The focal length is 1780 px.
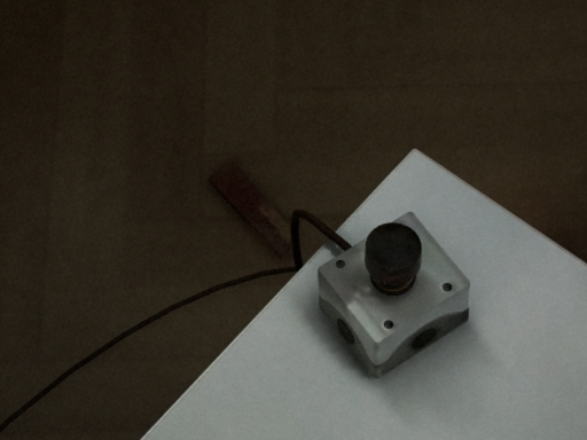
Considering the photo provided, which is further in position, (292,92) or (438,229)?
(292,92)

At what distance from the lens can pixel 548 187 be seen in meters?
2.142

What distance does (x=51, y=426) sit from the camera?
2.014 m

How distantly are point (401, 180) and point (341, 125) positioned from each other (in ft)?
2.927

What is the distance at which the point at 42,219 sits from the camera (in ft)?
7.056

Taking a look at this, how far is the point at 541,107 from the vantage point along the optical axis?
220.0 cm

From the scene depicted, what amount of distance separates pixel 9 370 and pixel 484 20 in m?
0.746

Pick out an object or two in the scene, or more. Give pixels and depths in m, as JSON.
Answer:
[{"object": "dark red block", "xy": [255, 212], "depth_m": 2.128}, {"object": "stop button", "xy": [374, 292], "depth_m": 1.202}]

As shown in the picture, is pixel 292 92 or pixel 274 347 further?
pixel 292 92

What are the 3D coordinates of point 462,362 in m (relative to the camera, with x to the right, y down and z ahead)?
(0.117, 0.099, 1.236)

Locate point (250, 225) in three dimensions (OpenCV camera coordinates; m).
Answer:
(-0.051, 0.006, 2.125)

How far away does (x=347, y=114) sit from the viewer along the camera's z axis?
2208 millimetres

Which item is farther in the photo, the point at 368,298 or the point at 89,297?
the point at 89,297

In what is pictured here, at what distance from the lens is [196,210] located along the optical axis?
2.148 metres

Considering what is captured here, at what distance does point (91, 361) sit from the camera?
2053 mm

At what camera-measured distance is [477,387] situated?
4.022ft

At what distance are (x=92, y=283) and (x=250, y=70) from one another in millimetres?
351

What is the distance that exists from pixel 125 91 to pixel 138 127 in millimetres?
58
